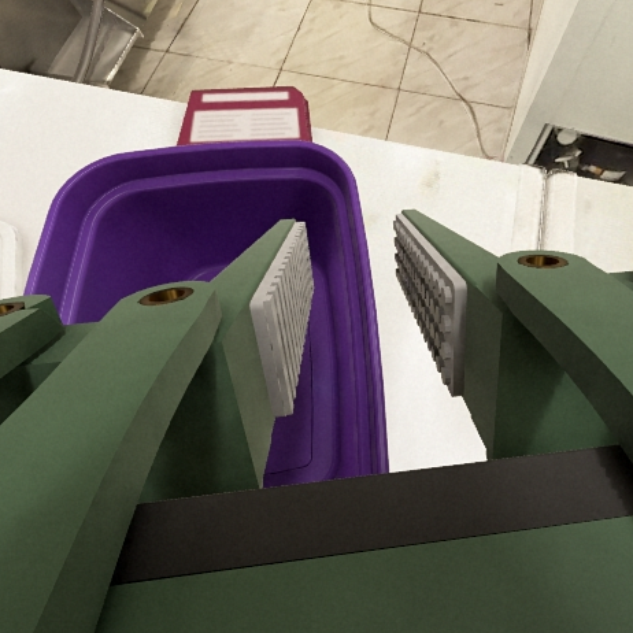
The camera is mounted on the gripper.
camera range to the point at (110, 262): 0.19 meters
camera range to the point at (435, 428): 0.24 meters
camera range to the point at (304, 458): 0.19 meters
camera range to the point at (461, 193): 0.30 meters
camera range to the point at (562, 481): 0.02 meters
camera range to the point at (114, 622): 0.02 meters
